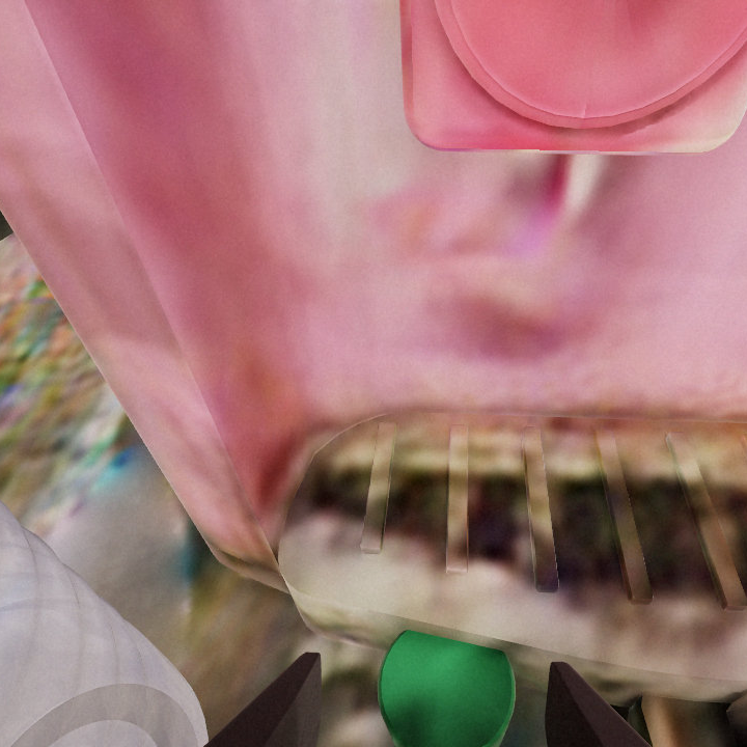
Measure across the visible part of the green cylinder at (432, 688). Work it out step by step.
Actual size ≈ 2.9 cm
Opposite edges: (377, 688), (515, 688)
Size in the image = 515 - 377 = 138 px
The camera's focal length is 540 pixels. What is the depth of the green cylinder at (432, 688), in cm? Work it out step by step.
Depth = focal length * actual size / size in the image = 540 * 2.9 / 138 = 11.3 cm
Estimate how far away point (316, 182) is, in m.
0.104
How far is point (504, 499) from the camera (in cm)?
13.9
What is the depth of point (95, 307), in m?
0.085
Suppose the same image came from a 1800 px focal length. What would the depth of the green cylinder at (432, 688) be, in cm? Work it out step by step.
Depth = focal length * actual size / size in the image = 1800 * 2.9 / 138 = 37.8 cm
